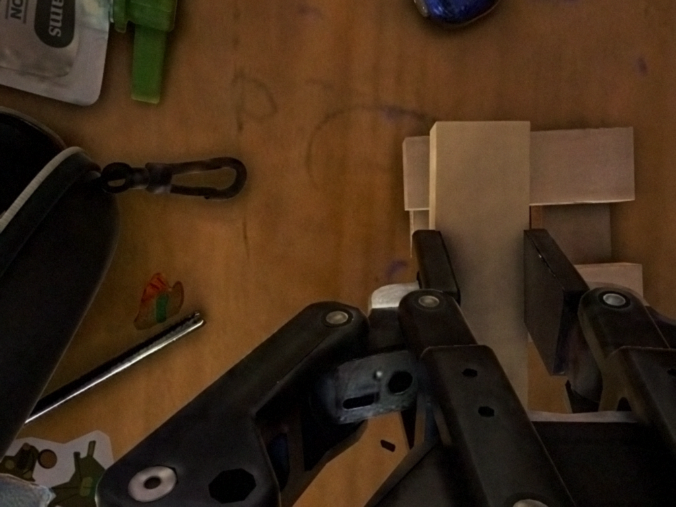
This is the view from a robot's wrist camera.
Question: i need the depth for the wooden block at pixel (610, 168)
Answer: ~208 mm.

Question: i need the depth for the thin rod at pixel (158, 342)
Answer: ~237 mm.

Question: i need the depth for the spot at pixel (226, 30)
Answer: ~239 mm.

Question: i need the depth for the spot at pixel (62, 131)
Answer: ~242 mm.

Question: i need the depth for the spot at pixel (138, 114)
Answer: ~241 mm.

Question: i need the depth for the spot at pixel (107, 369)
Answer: ~235 mm.

